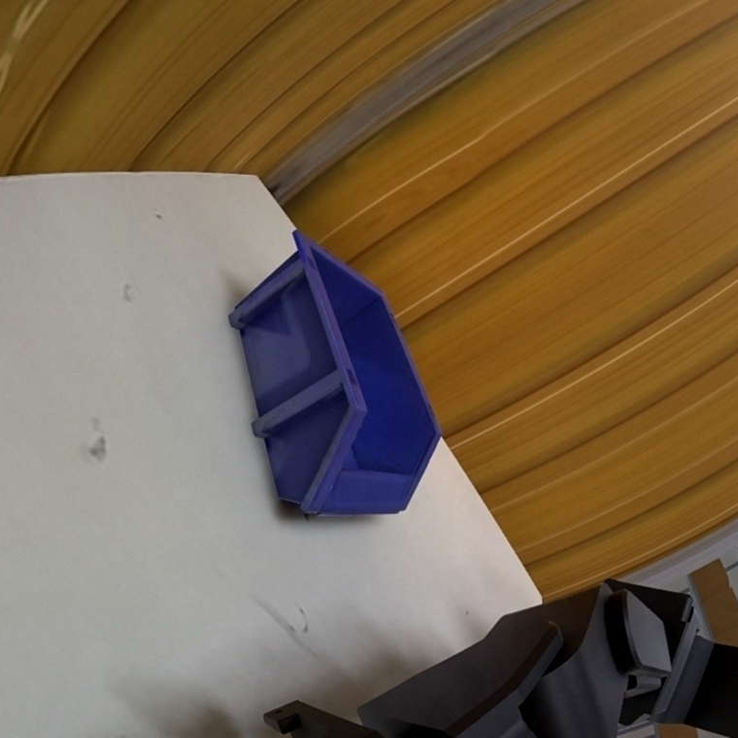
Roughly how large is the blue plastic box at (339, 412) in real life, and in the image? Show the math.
Physical size ≈ 18.3 cm
Endpoints: (280, 265), (380, 514)
Apparent size = √((380 - 280)² + (514 - 265)²) = 268 px
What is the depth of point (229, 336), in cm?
32.4
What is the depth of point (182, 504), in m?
0.219
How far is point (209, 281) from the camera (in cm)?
34.0
